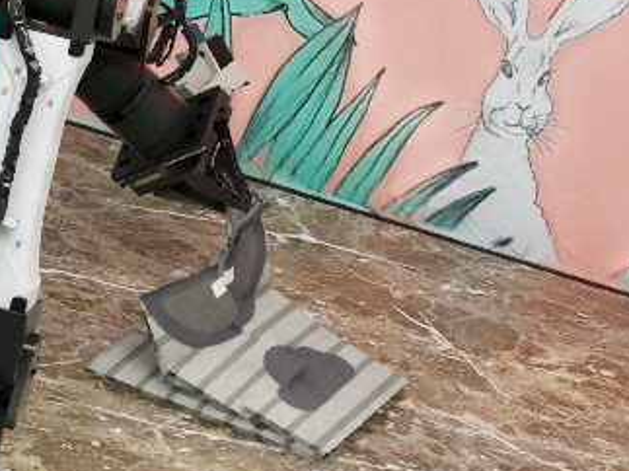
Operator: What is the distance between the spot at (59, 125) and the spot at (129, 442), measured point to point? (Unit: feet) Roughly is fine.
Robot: 1
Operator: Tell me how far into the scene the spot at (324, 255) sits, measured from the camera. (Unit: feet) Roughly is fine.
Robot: 10
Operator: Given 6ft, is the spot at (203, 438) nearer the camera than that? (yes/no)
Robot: No
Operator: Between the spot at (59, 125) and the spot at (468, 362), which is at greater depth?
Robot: spot at (468, 362)
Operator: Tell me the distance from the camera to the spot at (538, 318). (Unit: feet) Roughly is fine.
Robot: 10
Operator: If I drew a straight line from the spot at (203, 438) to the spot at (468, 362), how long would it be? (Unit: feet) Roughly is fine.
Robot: 1
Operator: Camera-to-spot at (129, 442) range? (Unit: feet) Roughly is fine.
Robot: 8
